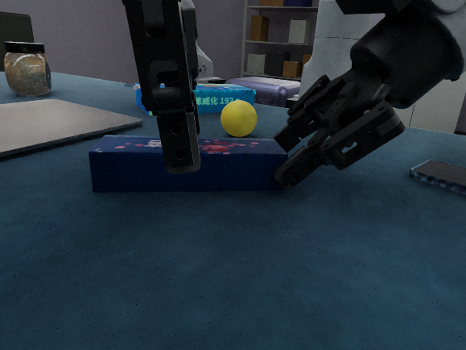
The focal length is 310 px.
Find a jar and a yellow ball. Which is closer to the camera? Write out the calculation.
Jar: at (24, 81), depth ≈ 59.3 cm
Yellow ball: at (237, 123), depth ≈ 41.4 cm
Compare the depths: 41.4 < 59.3
Answer: yellow ball
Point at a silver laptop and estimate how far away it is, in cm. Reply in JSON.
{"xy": [67, 118], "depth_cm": 42.5}
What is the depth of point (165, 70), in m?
0.181
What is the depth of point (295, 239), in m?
0.212
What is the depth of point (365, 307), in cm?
15.8
